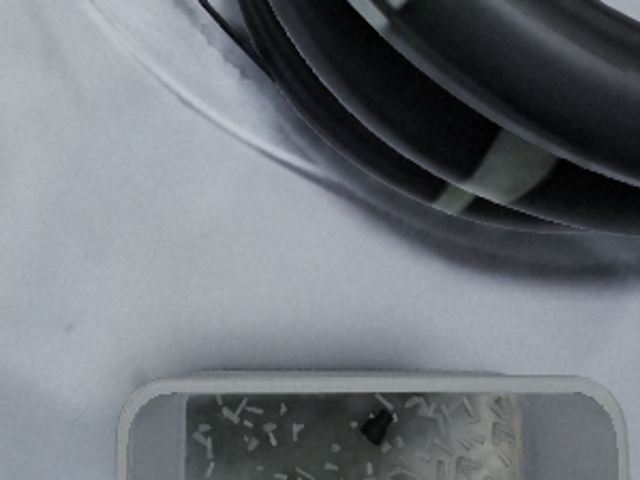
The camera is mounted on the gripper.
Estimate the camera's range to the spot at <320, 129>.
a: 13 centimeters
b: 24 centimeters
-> b
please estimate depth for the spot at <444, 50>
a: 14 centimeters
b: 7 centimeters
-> a
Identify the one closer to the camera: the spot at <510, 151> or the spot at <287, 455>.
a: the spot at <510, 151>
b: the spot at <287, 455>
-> a
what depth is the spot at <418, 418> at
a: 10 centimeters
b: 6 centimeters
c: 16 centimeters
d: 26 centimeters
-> d
